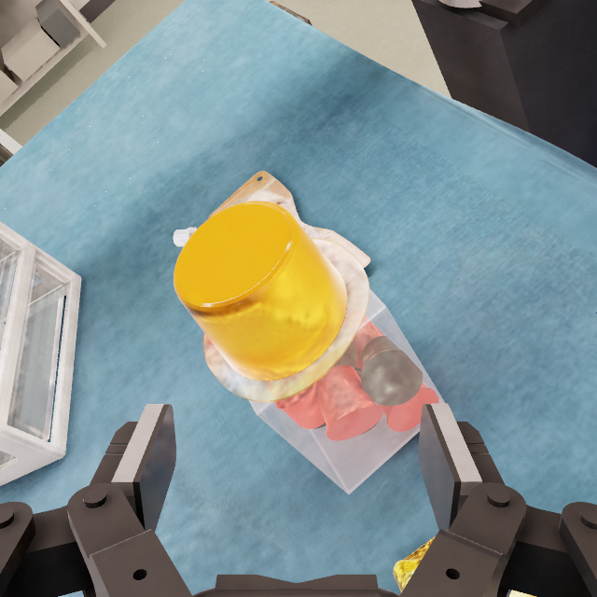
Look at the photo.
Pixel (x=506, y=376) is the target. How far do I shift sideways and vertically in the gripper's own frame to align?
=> To center pixel (x=506, y=376) on the tool axis, the gripper moves 122 mm right and 69 mm down.
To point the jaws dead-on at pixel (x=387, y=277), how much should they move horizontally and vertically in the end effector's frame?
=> Move the gripper 65 mm right and 44 mm down.
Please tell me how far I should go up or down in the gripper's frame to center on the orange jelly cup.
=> 13 mm up in the tool frame.
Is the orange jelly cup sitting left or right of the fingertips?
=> Left for the orange jelly cup.
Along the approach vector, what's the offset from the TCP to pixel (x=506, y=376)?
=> Close to 153 mm.
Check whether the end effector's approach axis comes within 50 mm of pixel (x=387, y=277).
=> nope
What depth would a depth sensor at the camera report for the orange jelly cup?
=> Its depth is about 246 mm.
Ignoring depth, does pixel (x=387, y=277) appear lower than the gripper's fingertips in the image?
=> Nope.
